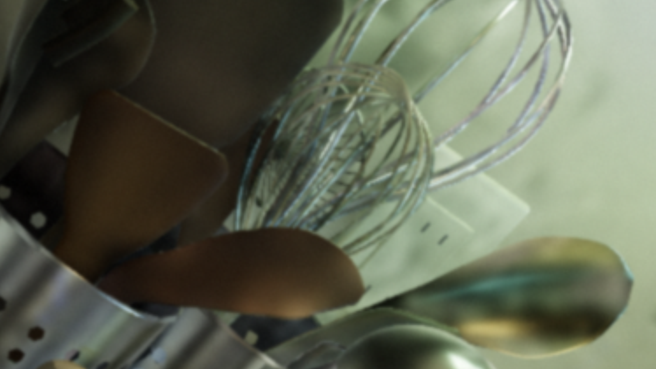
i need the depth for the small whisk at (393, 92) 1.38 metres.
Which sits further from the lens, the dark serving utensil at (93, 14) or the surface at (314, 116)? The surface at (314, 116).
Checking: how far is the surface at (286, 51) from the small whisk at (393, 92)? 0.05 metres.
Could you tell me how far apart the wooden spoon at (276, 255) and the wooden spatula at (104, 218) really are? 0.07 metres.
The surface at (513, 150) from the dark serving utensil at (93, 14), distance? 0.29 metres.
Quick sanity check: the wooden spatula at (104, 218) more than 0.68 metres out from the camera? Yes.
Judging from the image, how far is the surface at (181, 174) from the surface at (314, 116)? 0.14 metres.
